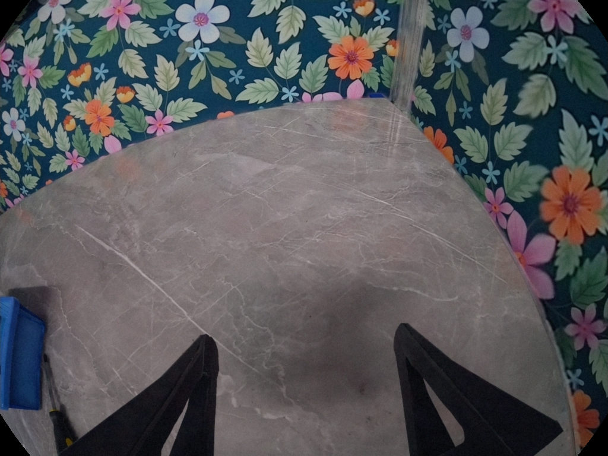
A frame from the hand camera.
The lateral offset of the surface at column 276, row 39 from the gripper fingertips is 0.028 m left.
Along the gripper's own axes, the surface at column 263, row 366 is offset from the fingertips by 0.029 m left, 0.077 m down and 0.035 m forward.
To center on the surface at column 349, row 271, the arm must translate right.
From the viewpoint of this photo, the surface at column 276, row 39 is 0.319 m away.
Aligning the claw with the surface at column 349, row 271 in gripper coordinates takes 0.042 m right and 0.038 m down.
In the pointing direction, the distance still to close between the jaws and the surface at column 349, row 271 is 0.099 m.
